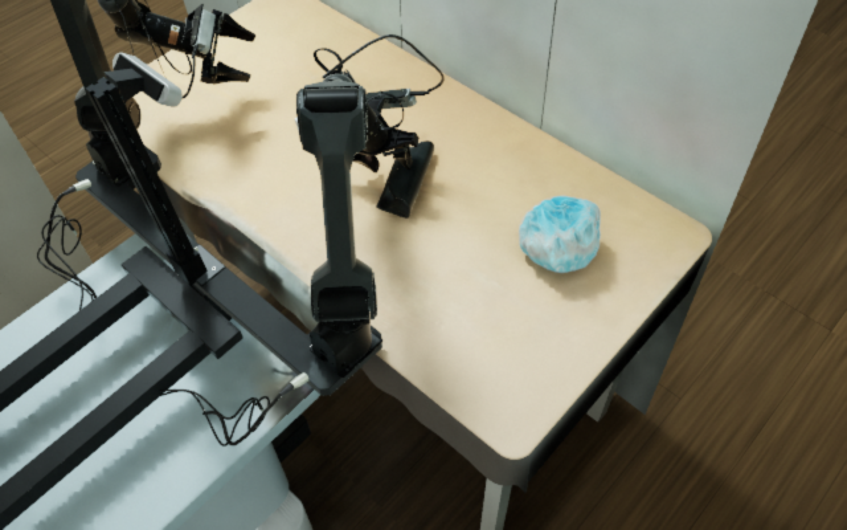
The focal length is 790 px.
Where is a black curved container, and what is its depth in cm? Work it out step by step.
Pixel: (393, 196)
Edge pixels: (391, 169), (422, 182)
Size in pixels = √((422 − 391)² + (182 − 169)²) = 34 px
Actual size ≈ 6.8 cm
Distance = focal length × actual size / size in pixels = 790 × 6.8 / 34 = 158.0 cm
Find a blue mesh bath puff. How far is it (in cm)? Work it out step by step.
Pixel: (553, 244)
Edge pixels: (518, 233), (600, 233)
Size in pixels = 600 − 518 = 82 px
Actual size ≈ 14.5 cm
Distance = focal length × actual size / size in pixels = 790 × 14.5 / 82 = 139.7 cm
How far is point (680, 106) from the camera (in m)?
1.363
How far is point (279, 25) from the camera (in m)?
1.855
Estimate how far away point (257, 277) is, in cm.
150.9
